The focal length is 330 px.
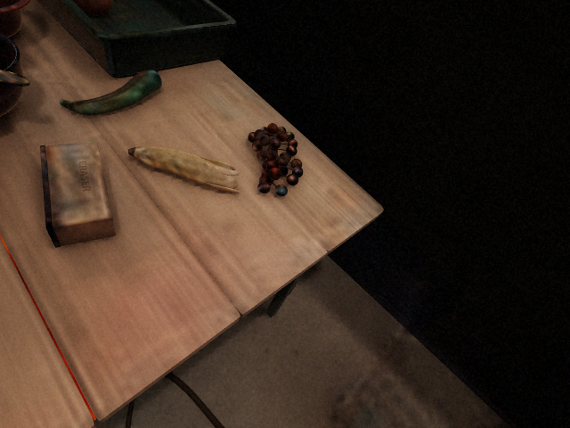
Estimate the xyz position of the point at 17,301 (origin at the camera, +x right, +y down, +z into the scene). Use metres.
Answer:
(-0.248, 0.081, 0.304)

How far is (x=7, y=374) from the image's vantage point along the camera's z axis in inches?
10.61

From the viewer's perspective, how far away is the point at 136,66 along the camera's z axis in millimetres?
547

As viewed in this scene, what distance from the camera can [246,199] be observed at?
0.457 metres

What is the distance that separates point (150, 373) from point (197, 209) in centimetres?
19.5

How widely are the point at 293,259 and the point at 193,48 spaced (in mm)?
443

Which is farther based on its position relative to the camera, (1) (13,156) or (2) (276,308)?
(2) (276,308)

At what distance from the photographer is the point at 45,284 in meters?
0.319

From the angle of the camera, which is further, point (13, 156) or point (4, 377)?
point (13, 156)

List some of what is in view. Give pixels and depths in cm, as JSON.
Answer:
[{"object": "metal utensil", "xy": [4, 75], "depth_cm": 37.1}, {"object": "yellow banana", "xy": [157, 159], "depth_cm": 42.8}, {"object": "block eraser", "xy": [69, 209], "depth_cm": 33.6}, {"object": "curved green vegetable", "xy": [121, 97], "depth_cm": 48.4}, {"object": "dark red grapes", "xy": [261, 136], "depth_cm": 49.8}]

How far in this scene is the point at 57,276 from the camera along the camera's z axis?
327 mm

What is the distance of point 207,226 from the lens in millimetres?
411

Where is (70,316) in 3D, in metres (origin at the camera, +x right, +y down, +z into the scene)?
(-0.201, 0.096, 0.309)

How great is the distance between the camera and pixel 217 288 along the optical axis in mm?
365

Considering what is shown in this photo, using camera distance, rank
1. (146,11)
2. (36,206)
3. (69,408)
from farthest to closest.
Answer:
(146,11), (36,206), (69,408)

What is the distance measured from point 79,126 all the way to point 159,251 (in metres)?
0.234

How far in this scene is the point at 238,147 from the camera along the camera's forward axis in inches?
20.43

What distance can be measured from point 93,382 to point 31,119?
1.186ft
